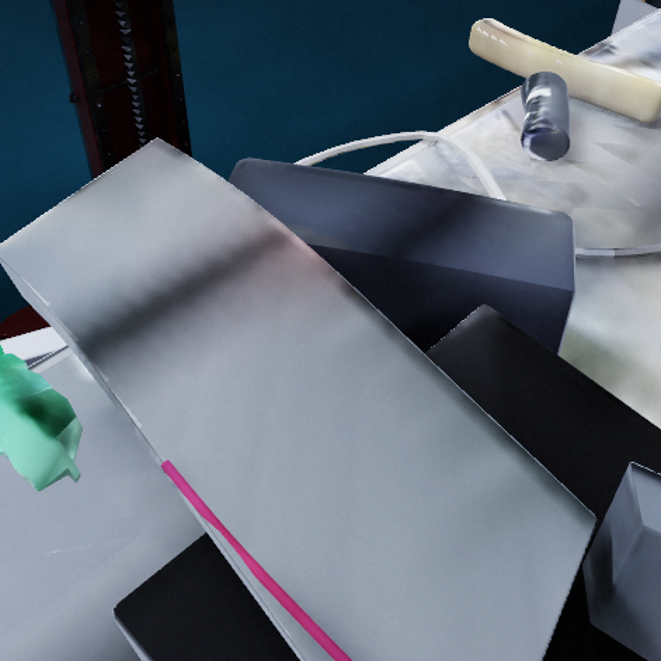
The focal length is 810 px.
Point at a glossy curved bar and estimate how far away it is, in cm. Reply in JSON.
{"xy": [583, 79], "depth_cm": 50.9}
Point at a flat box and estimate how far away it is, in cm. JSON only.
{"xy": [146, 305], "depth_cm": 24.7}
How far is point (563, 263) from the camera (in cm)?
31.7
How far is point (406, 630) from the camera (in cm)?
17.3
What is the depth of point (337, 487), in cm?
20.0
